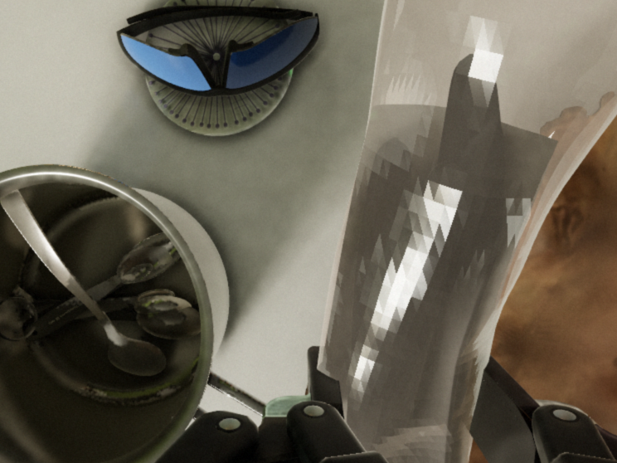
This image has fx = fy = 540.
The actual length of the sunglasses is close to 4.9 in.
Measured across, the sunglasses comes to 2.4 in.
